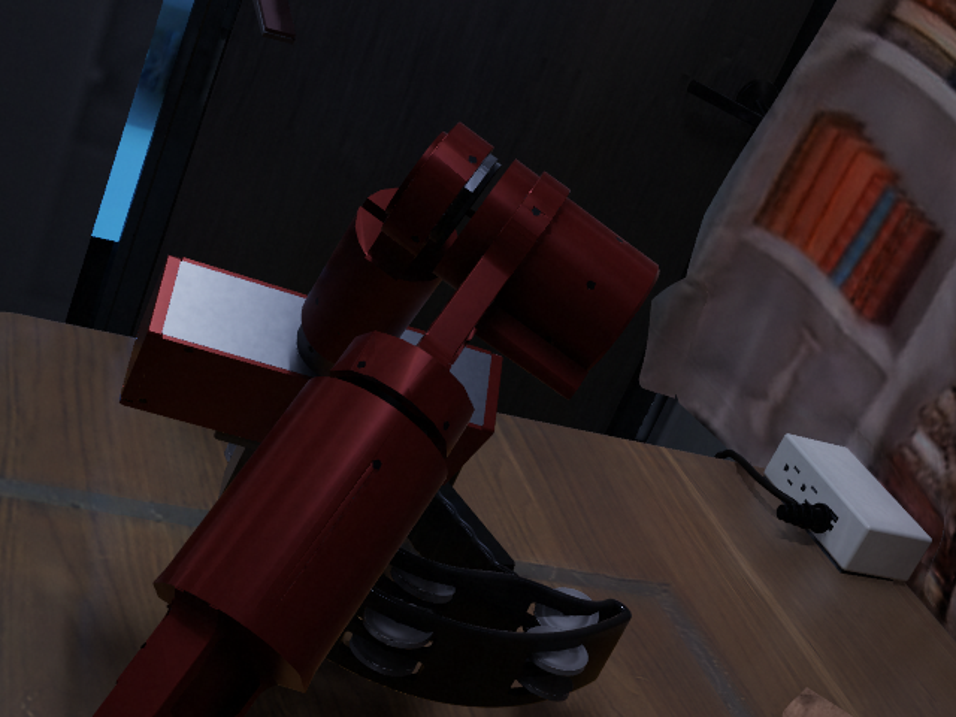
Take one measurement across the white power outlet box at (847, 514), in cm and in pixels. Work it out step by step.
Actual size ~ 15.7 cm
Endpoints: (779, 442), (908, 579)
Apparent size = sqrt((908 - 779)**2 + (579 - 442)**2) = 188 px
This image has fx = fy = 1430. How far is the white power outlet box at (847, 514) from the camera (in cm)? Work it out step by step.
Distance from the camera = focal length * actual size / apparent size = 1430 * 15.7 / 188 = 119.4 cm
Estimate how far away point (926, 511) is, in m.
1.186
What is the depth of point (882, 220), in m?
1.265
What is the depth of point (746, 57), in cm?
240.5
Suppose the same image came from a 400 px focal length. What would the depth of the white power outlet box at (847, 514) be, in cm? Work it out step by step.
Distance from the camera = focal length * actual size / apparent size = 400 * 15.7 / 188 = 33.4 cm
